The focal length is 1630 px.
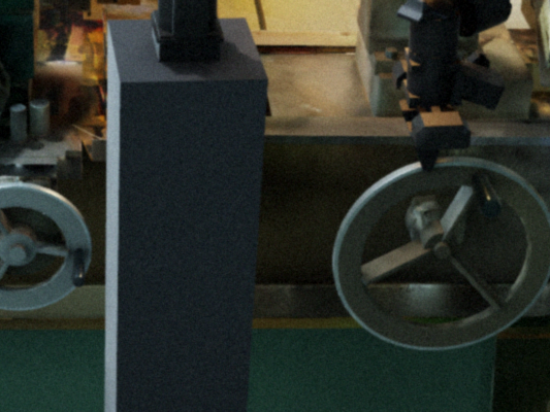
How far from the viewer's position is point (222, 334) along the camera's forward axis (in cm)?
168.4

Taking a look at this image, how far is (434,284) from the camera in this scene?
82.75 inches

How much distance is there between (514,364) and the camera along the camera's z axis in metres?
2.69

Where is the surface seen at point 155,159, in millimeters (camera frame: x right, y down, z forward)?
(-115, -45, 1563)

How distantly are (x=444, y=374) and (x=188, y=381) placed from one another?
0.62 metres

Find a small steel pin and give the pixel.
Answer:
(15, 130)

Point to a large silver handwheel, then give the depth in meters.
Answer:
(384, 323), 2.045 meters

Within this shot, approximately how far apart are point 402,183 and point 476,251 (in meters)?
0.23

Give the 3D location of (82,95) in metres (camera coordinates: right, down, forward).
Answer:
(-0.243, -0.140, 2.046)

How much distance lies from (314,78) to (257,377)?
41.2 centimetres

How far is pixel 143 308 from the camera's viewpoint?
1650 millimetres

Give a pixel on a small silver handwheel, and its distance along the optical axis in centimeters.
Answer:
(1,233), 186.0 centimeters

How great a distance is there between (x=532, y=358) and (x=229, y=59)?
4.176 ft

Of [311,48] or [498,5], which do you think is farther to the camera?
[311,48]

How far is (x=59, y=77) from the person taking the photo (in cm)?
208.3

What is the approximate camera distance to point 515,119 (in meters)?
2.07

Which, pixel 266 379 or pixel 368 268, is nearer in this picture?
pixel 368 268

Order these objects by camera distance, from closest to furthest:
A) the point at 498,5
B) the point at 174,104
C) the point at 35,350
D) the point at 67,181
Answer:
the point at 174,104, the point at 498,5, the point at 67,181, the point at 35,350

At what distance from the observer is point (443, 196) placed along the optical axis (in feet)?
6.80

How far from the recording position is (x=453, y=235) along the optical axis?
6.629 feet
